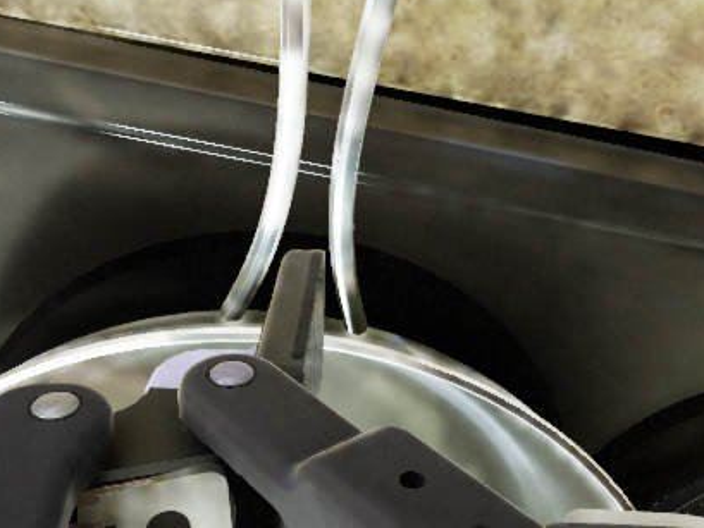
what's the in-plane offset to pixel (450, 315) from the tool tip's line
A: left: 13 millimeters, then up: 95 millimeters
B: left: 13 millimeters, then down: 95 millimeters
B: left: 13 millimeters, then down: 95 millimeters
Which way is pixel (262, 119) from the fingertips, left or right, and how far?
A: right: 75 millimeters
B: left: 75 millimeters
B: left: 75 millimeters
What's the remaining forward stroke to pixel (450, 315)?
A: 297 millimeters
B: 162 millimeters
B: 162 millimeters
